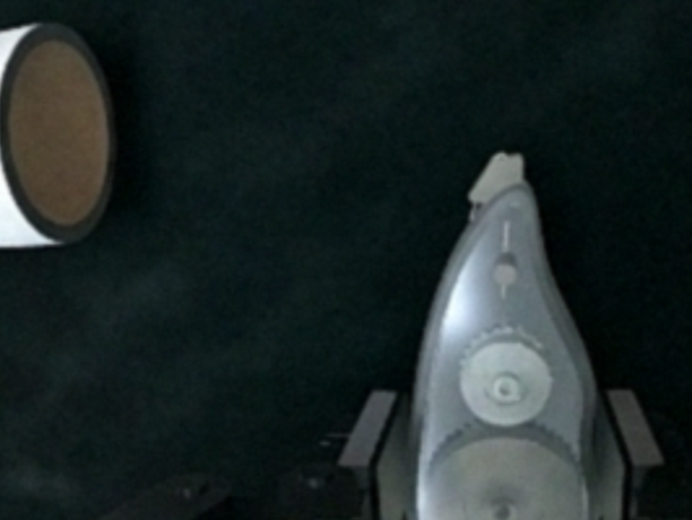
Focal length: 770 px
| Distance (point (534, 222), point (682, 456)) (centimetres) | 4.9 |
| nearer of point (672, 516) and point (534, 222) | point (672, 516) |
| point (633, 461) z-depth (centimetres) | 11.2 |
